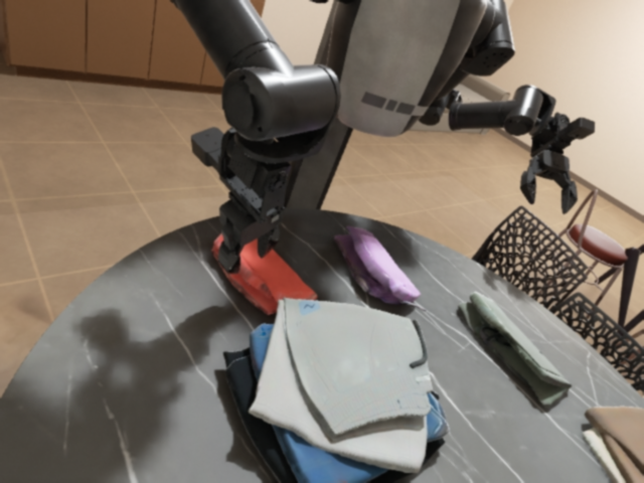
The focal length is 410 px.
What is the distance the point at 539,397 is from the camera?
2.675ft

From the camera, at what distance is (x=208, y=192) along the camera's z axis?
236.8 cm

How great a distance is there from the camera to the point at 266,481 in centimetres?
53.6

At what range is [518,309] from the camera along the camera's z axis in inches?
42.39

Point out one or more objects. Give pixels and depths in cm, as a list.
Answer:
- green drawstring shorts (529, 362): 82.7 cm
- black lattice chair (486, 244): 172.0 cm
- purple drawstring shorts (374, 268): 87.8 cm
- blue denim shorts (313, 463): 52.4 cm
- grey shorts (348, 378): 61.1 cm

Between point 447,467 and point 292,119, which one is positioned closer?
point 292,119

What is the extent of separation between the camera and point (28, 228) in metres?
1.71

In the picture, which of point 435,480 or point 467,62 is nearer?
point 435,480

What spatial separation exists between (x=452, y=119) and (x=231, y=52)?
92.1 centimetres

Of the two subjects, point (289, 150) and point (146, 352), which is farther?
point (146, 352)

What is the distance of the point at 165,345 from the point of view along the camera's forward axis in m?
0.64

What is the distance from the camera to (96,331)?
2.026 ft

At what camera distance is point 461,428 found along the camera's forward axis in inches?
28.02

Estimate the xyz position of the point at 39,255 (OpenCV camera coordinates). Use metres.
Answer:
(-1.125, 0.054, 1.627)

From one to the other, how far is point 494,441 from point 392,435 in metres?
0.25

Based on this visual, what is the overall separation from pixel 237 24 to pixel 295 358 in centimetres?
44.8

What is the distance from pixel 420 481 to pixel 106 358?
0.50 m

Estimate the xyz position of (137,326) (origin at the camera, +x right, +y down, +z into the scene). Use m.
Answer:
(-0.293, 0.135, 0.648)
